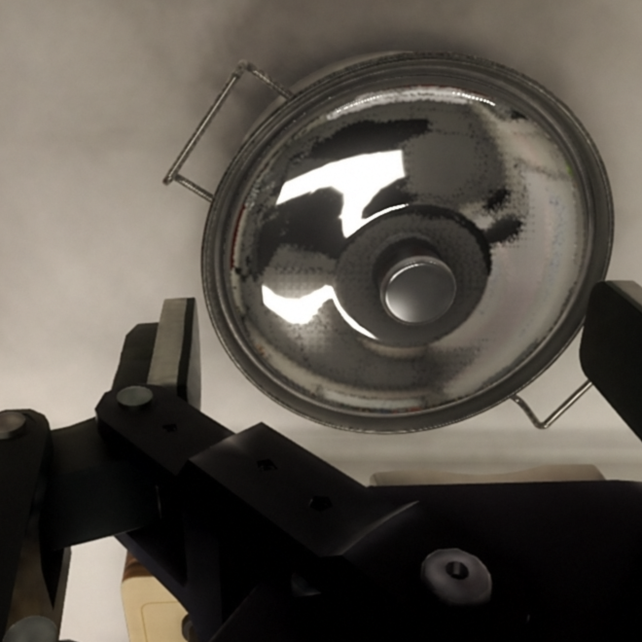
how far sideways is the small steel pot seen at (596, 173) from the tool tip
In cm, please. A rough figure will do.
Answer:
Centering the tool tip on the small steel pot seen at (596, 173) calls for a sideways translation of 5 centimetres right.
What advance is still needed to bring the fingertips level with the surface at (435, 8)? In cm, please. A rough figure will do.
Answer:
Along where the gripper points, the separation between its tips and the surface at (435, 8) is 5 centimetres.
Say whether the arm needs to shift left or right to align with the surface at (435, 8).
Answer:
To line up with the surface at (435, 8), the gripper must shift right.
